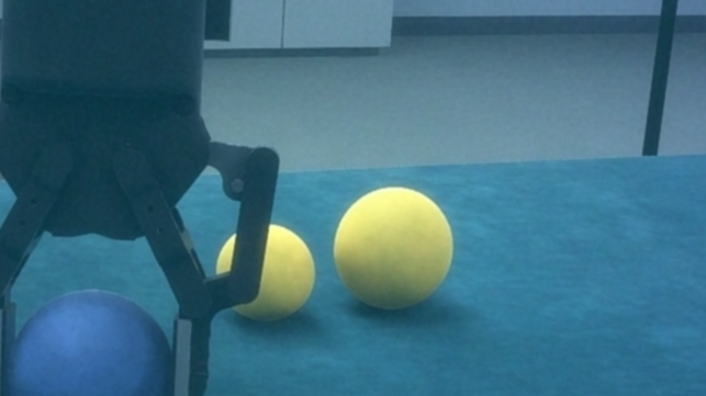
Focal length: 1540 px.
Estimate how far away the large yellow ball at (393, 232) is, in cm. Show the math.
True size ≈ 6.2 cm
Edges: (393, 187), (393, 309)
Apparent size = 309 - 187 = 122 px
Distance from the camera = focal length × true size / apparent size = 1540 × 6.2 / 122 = 78.3 cm
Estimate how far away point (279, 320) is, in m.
0.774
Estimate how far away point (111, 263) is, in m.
0.849
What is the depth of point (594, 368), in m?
0.733
